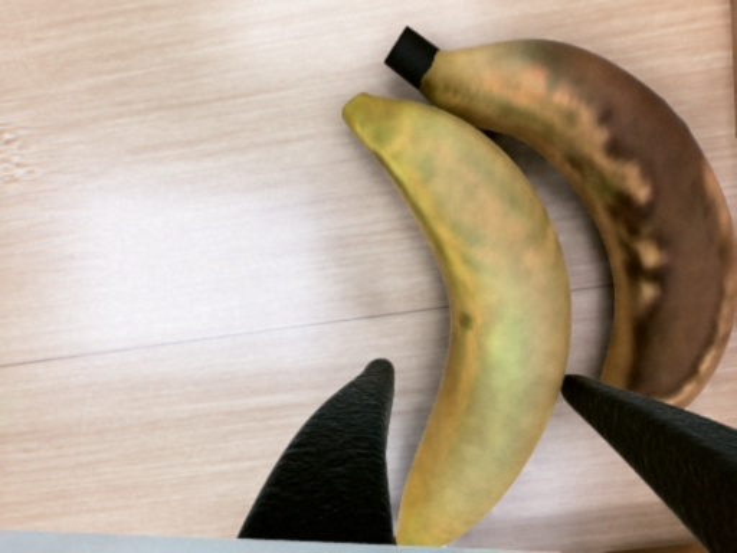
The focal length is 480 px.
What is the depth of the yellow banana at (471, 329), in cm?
15.0
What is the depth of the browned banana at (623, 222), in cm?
14.4
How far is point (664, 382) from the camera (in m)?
0.151
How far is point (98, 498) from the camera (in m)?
0.196
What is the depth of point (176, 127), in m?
0.175
